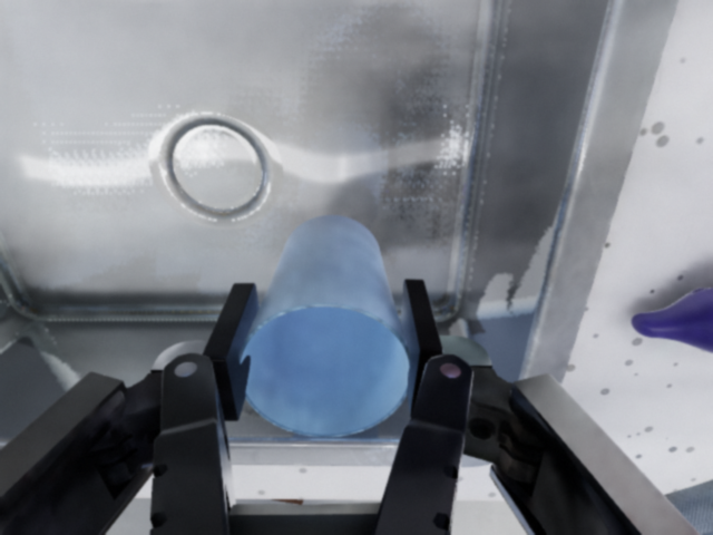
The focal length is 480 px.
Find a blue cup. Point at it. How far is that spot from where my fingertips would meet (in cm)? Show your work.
Where the fingertips would meet: pixel (330, 308), depth ~ 15.4 cm
Blue cup: pixel (351, 323), depth ~ 18.1 cm
Forward = object depth - fingertip depth = 18.1 - 15.4 = 2.7 cm
Right of the fingertips ~ 0.7 cm
Down from the fingertips ~ 0.8 cm
Straight-line distance = sqrt(forward**2 + right**2 + down**2) = sqrt(2.7**2 + 0.7**2 + 0.8**2) = 2.9 cm
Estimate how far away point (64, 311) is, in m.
0.230
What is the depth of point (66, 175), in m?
0.196
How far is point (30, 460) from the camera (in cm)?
8.8
